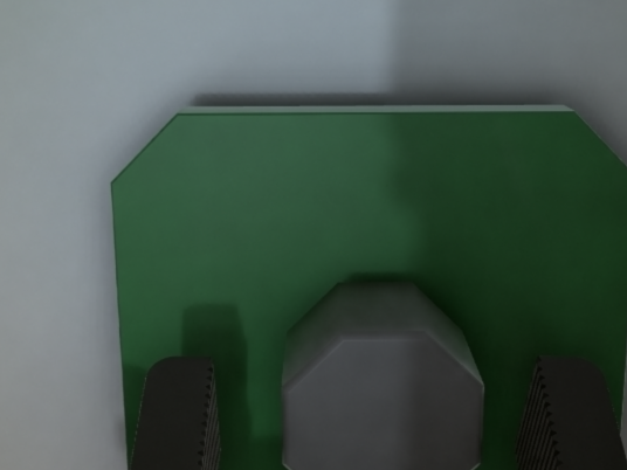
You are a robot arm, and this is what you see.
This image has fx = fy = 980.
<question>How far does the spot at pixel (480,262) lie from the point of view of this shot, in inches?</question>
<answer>5.2 inches</answer>
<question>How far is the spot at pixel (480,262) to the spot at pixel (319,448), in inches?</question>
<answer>1.3 inches</answer>
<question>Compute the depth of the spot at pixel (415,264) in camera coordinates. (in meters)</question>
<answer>0.132 meters</answer>
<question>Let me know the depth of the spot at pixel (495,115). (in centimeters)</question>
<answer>12.7 centimeters</answer>
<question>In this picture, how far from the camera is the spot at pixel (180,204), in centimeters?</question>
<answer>13.0 centimeters</answer>
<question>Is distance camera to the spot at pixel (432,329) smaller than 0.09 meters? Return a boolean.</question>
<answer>false</answer>
